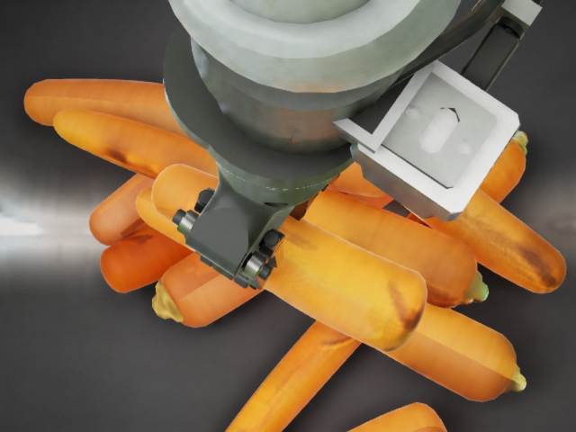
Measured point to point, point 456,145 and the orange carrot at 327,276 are 22.2 cm apart.
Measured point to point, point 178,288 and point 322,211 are 8.8 cm apart.
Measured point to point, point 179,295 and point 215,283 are 2.0 cm apart.
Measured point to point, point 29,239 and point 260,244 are 30.1 cm apart.
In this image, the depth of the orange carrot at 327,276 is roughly 77.5 cm.
